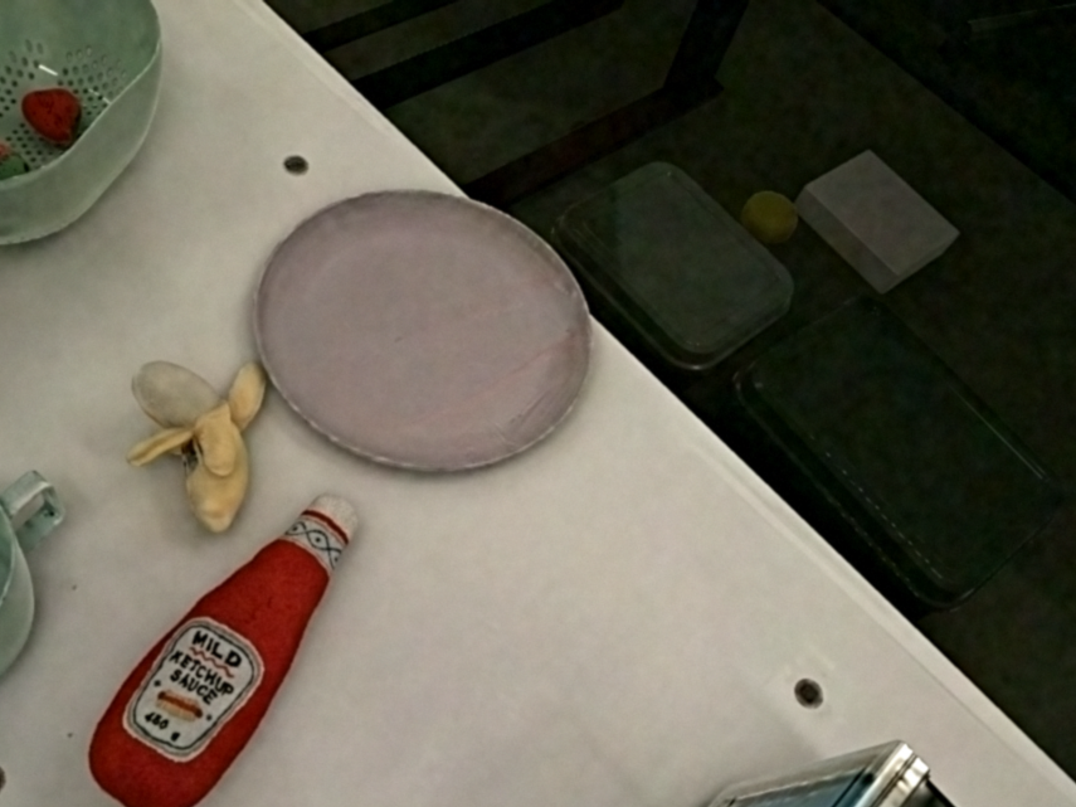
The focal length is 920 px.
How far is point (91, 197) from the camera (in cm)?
70.0
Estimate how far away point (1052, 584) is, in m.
1.475
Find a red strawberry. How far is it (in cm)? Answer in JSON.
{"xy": [62, 105], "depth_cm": 73.1}
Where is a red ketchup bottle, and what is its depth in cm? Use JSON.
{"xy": [170, 771], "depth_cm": 50.1}
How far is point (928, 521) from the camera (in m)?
1.292
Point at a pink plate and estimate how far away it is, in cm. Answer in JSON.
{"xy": [404, 302], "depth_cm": 75.2}
